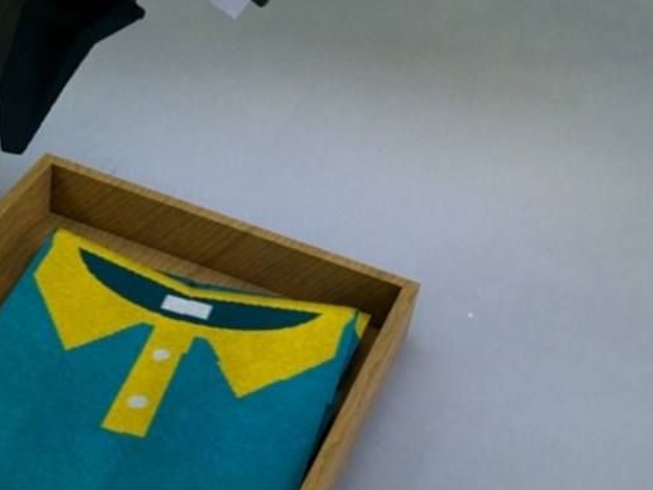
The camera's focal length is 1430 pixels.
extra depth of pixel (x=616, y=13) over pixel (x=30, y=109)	55.7 cm.
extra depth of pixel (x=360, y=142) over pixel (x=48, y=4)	34.2 cm.
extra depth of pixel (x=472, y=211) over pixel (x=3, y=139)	31.3 cm.
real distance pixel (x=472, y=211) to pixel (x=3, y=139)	38.8 cm.
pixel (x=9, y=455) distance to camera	66.6 cm.
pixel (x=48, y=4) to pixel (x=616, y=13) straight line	65.5 cm.
